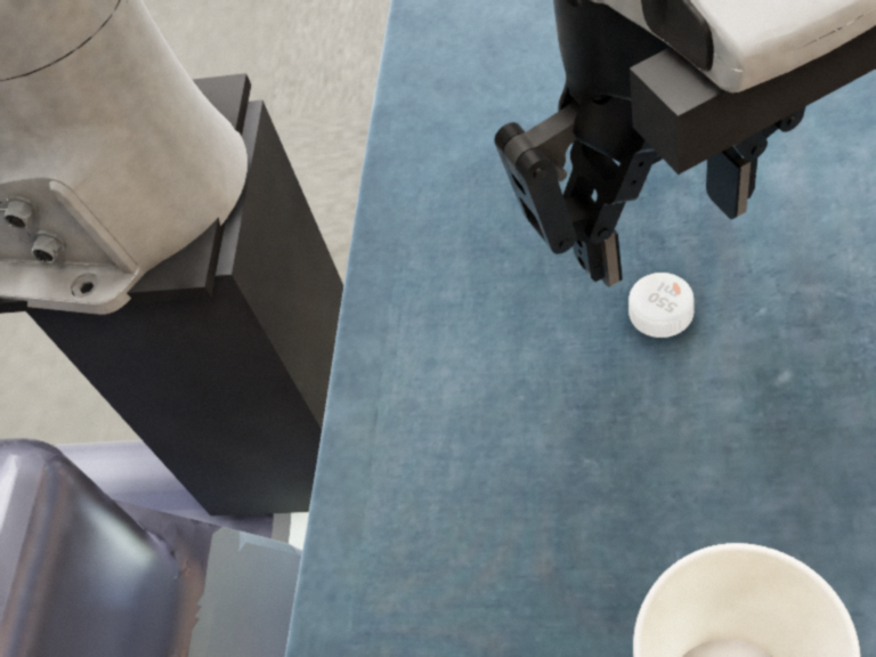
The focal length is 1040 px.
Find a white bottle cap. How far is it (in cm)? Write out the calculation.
Position in the image: (670, 295)
Edges: (628, 305), (693, 305)
Apparent size = 693 - 628 = 65 px
Physical size ≈ 3.1 cm
Depth = focal length × physical size / apparent size = 1040 × 3.1 / 65 = 49.6 cm
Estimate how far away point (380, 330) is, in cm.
55.3
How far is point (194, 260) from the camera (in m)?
0.592
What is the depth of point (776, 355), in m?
0.503
